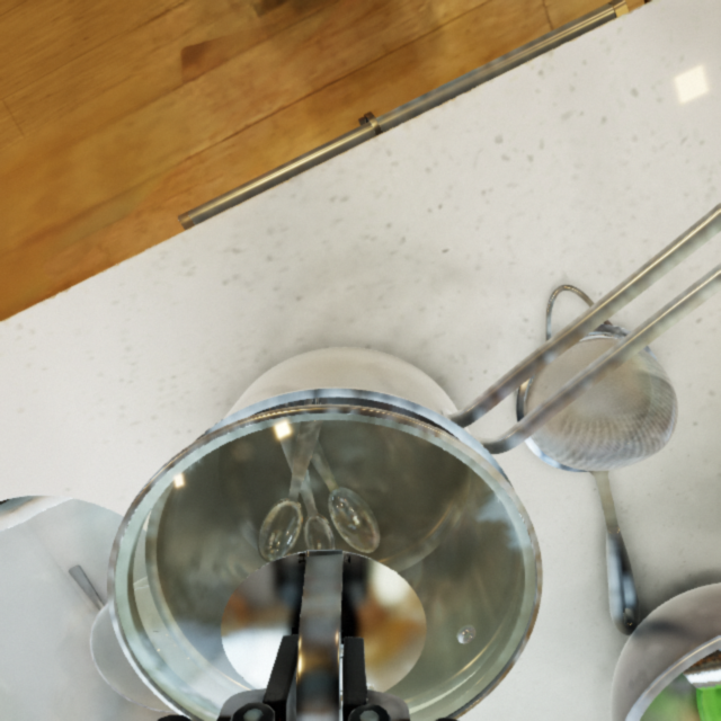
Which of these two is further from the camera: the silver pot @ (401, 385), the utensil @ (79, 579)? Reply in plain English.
Of the silver pot @ (401, 385) and the utensil @ (79, 579), the more distant from the viewpoint is the utensil.
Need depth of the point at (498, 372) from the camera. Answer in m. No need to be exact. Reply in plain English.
The z-distance from the camera to the point at (498, 372) is 0.31 m.
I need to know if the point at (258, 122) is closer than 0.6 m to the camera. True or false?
False.
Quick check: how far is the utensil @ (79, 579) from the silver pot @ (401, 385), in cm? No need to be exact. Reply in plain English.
A straight line from the utensil @ (79, 579) to the silver pot @ (401, 385) would be 57 cm long.
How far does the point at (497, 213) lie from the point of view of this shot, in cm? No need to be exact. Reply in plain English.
Along the camera's viewing axis, the point at (497, 213) is 28 cm out.
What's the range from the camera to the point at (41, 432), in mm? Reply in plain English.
Measured from the camera, the point at (41, 432) is 318 mm away.
